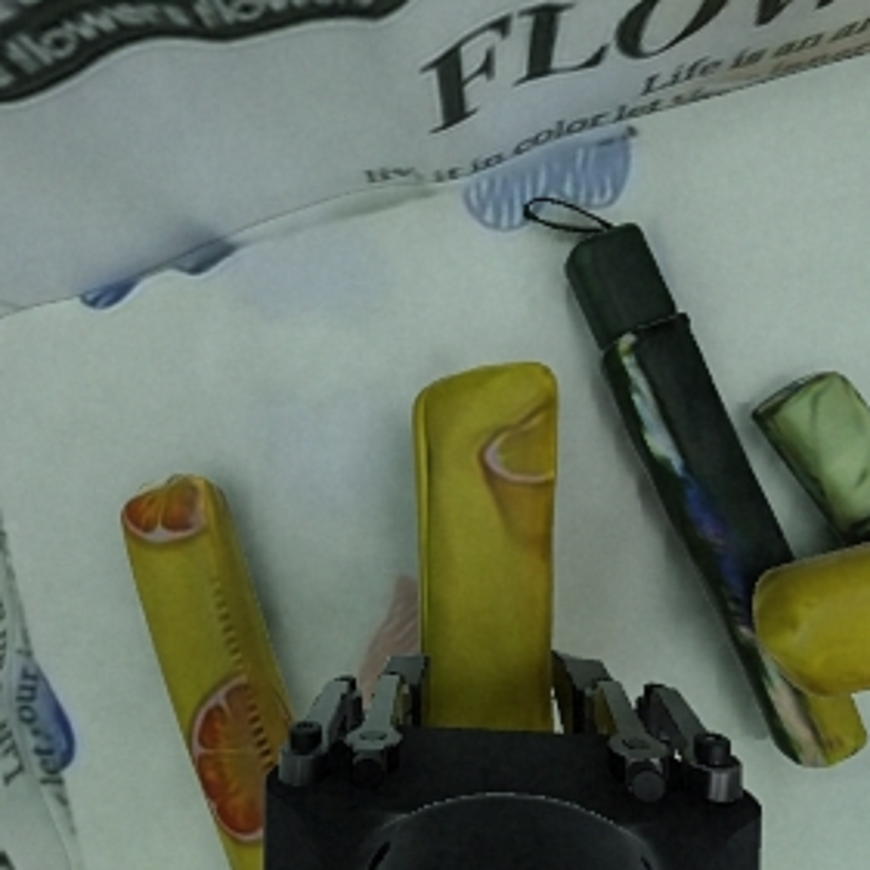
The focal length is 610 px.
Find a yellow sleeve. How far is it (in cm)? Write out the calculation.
Position in the image: (484, 667)
Edge pixels: (418, 546), (554, 546)
Size in pixels = 554 − 418 = 136 px
Physical size ≈ 4.5 cm
Distance = focal length × physical size / size in pixels = 610 × 4.5 / 136 = 20.2 cm
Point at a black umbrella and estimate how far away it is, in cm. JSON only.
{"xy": [614, 289], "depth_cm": 26.8}
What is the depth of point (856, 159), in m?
0.293
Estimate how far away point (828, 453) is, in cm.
25.7
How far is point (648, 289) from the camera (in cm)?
26.8
